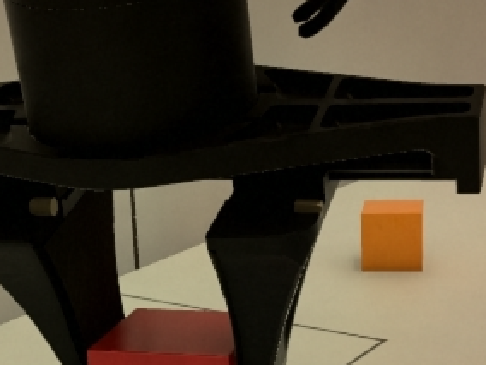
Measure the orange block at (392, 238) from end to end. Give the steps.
True size ≈ 4.9 cm
Opposite edges: (392, 200), (392, 272)
Size in the image = 272 − 200 = 72 px
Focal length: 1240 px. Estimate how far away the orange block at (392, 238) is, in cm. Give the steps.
Distance = focal length × true size / size in the image = 1240 × 4.9 / 72 = 84.4 cm
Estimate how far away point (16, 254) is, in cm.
30.8
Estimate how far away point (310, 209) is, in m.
0.290
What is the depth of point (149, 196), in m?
0.858
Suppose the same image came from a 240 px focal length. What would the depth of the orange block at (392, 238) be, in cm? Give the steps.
Distance = focal length × true size / size in the image = 240 × 4.9 / 72 = 16.3 cm
